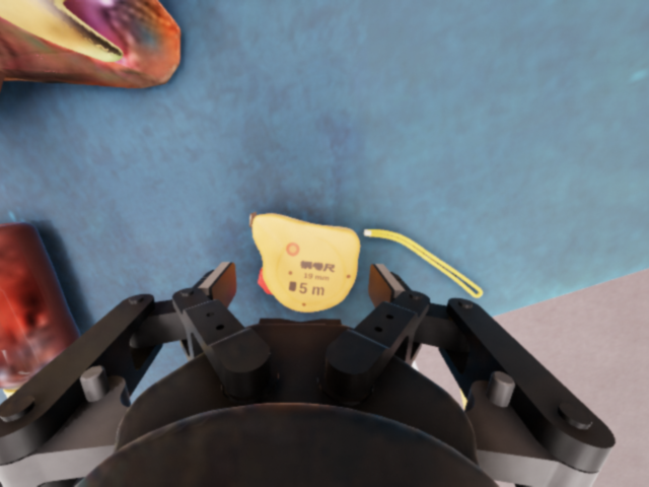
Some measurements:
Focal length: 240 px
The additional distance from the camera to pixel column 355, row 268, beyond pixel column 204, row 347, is 0.098 meters.
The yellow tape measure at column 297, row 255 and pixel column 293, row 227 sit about 0.019 meters from each other.
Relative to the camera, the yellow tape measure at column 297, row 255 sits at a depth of 0.157 meters.
